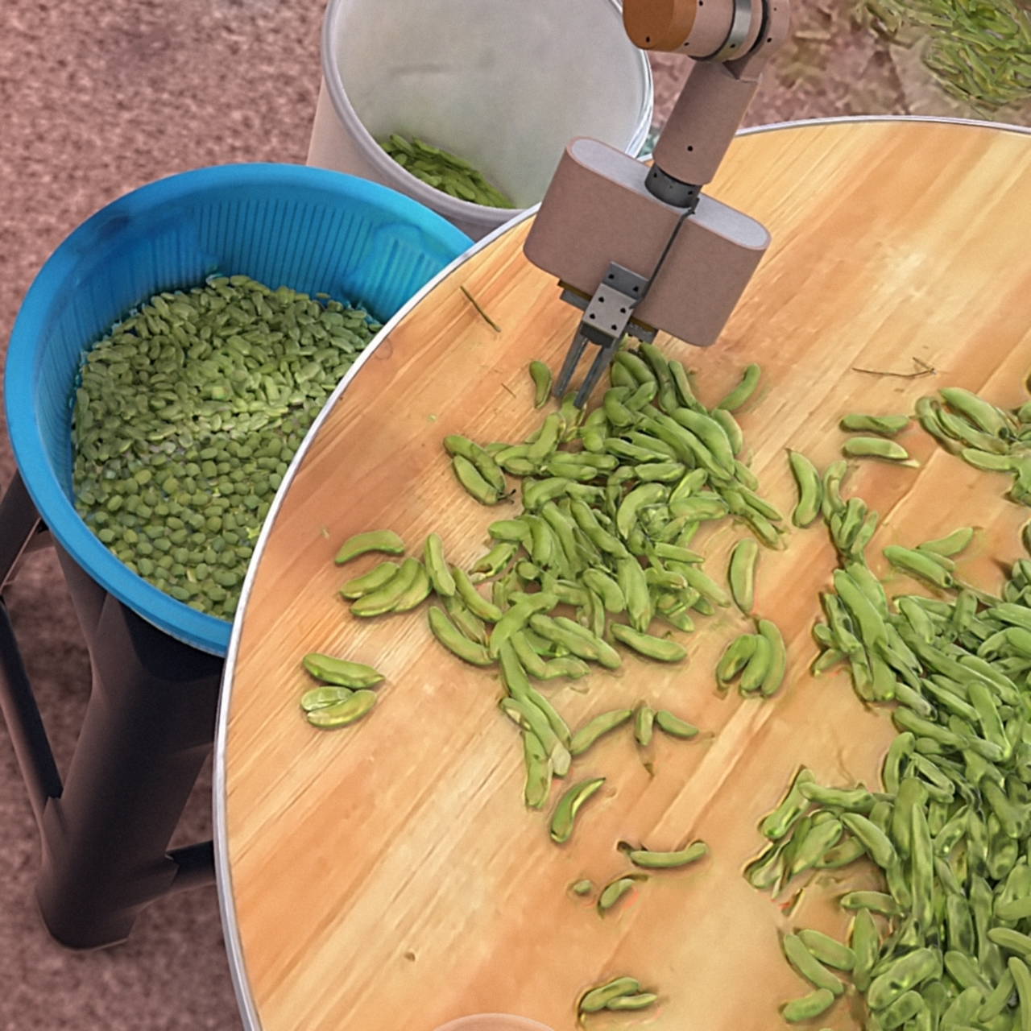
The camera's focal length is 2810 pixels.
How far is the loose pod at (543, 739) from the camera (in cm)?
182.2
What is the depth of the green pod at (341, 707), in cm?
179.2
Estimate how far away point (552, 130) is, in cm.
281.1
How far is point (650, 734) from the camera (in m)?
1.809
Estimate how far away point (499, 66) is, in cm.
280.8
